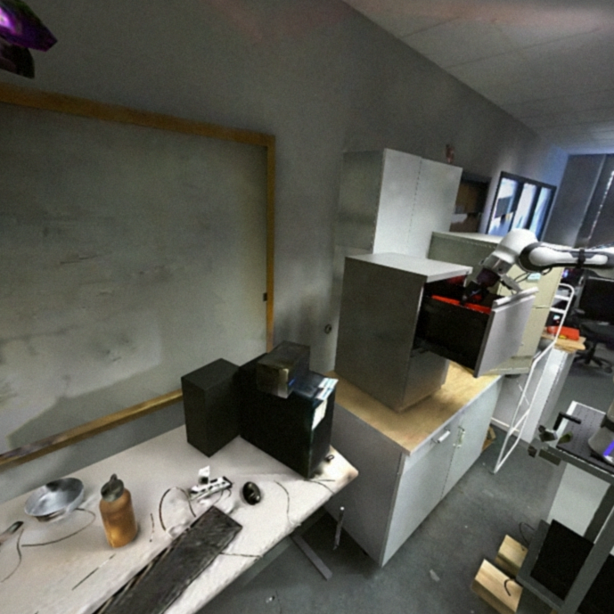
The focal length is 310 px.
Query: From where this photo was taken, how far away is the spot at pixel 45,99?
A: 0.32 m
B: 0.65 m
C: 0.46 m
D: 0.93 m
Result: D
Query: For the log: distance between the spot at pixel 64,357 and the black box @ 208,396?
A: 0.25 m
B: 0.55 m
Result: B
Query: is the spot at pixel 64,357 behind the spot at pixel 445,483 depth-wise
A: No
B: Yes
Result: A
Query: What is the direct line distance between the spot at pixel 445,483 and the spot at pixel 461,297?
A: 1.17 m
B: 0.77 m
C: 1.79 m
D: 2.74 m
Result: A
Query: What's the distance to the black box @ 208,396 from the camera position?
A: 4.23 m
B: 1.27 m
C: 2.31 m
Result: B
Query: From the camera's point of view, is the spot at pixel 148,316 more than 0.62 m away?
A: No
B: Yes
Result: B
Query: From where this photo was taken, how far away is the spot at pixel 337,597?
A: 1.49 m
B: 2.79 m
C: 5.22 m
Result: A
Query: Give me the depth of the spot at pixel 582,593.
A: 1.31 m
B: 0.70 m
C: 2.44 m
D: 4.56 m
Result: A
